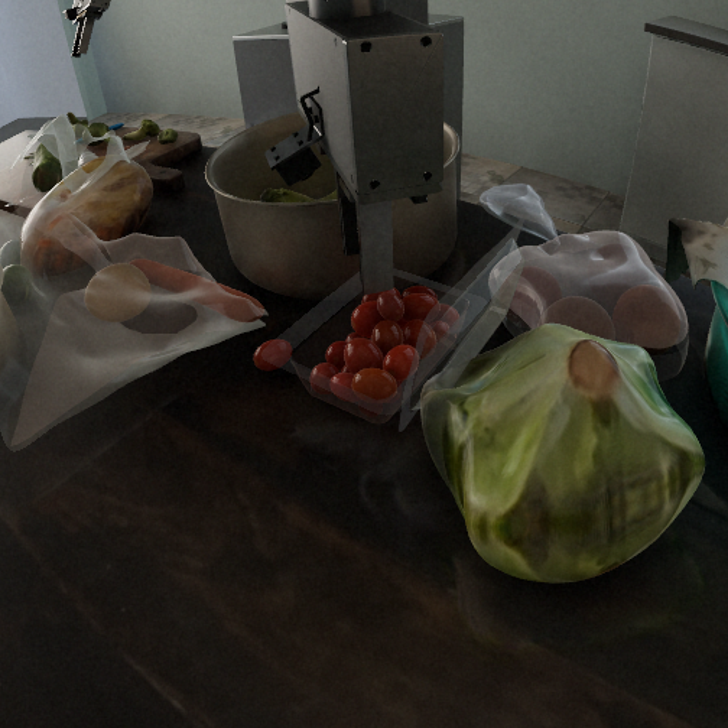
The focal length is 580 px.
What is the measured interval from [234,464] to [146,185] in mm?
431

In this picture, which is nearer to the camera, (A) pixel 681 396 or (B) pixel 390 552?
(B) pixel 390 552

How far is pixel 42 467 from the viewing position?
38.7cm

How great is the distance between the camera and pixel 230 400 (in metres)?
0.43

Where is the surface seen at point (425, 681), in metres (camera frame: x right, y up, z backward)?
(0.032, -0.161, -0.262)

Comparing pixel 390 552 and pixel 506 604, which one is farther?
pixel 390 552

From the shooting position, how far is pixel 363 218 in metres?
0.34

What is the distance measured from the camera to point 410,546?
324 millimetres

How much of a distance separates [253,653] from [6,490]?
0.24 m

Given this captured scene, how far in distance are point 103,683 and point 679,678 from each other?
321 millimetres

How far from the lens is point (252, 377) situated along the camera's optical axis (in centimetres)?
44.3

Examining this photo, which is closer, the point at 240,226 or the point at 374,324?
the point at 374,324

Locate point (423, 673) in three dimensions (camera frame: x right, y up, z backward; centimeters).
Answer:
(3.1, -15.8, -26.5)

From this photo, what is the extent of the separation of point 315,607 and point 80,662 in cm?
14.5

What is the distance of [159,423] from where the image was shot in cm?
41.3

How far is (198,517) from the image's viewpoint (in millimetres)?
348

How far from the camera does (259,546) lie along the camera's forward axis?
0.33m
